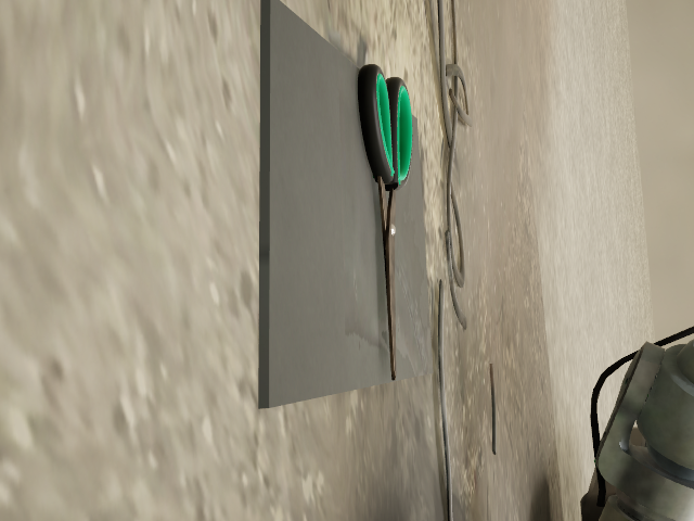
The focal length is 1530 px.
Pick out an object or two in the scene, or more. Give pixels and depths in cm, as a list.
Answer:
- green handled scissors (375, 93): 86.6 cm

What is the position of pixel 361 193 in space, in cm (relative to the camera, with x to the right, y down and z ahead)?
(0.8, -3.8, 86.1)

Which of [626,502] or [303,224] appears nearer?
[303,224]

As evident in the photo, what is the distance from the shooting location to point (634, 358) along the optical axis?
1101 mm

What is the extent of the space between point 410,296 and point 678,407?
8.83 inches

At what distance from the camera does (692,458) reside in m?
1.071

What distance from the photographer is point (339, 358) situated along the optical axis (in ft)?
2.562

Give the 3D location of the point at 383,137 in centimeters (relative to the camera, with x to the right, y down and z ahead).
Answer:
(2.1, -7.0, 87.5)

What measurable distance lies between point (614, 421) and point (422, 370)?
0.610ft

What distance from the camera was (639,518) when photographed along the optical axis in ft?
3.589

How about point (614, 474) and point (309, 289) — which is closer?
point (309, 289)

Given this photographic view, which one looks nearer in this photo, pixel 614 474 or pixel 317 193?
pixel 317 193

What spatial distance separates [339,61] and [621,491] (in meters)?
0.433

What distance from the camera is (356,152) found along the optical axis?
0.856 m

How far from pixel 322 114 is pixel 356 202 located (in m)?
0.075

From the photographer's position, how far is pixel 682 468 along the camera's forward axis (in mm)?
1092

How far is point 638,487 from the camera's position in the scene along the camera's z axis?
108.9 centimetres

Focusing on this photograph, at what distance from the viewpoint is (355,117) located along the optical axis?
2.825 feet
